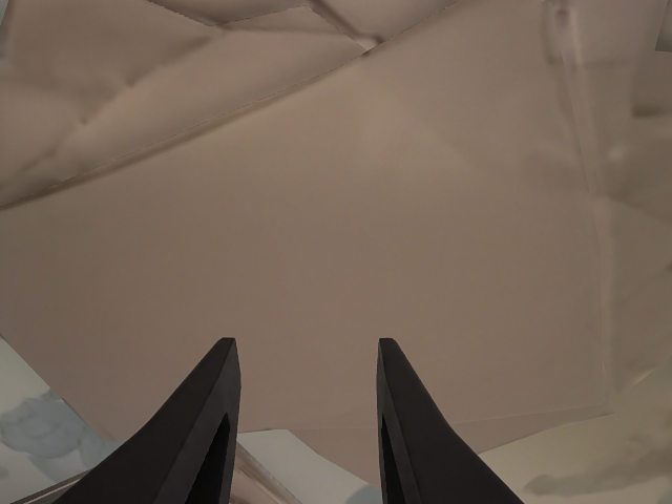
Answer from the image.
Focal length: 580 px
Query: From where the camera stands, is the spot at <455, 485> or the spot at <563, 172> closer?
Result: The spot at <455, 485>.
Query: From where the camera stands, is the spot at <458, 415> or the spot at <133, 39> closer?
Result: The spot at <133, 39>.
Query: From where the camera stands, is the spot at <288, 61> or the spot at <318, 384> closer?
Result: The spot at <288, 61>.
